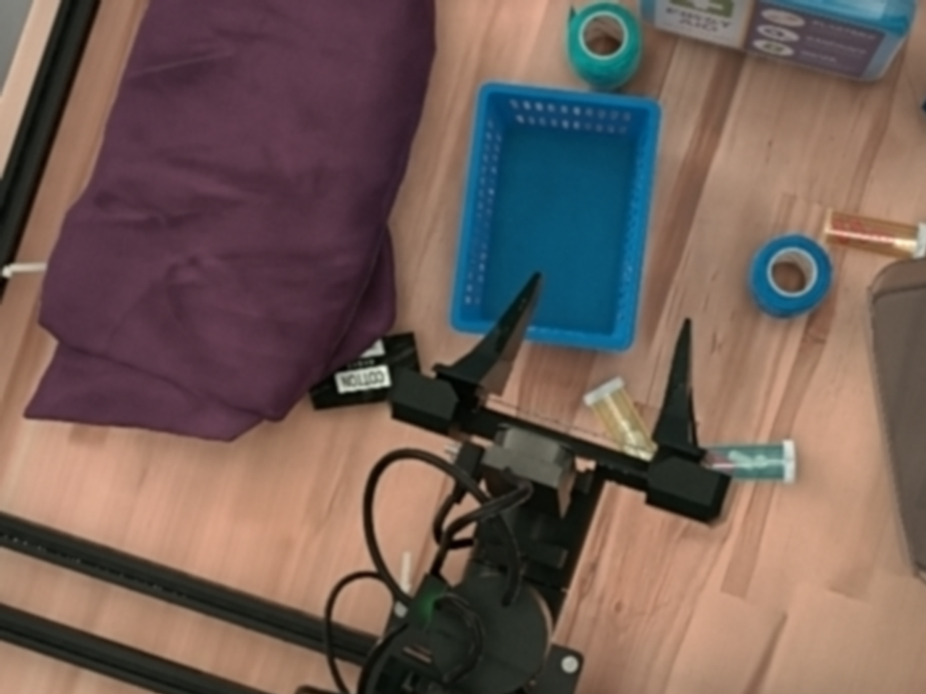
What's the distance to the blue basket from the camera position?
around 113.4 centimeters

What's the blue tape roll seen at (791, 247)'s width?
around 5.6 centimeters

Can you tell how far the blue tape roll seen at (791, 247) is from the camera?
around 107.7 centimeters

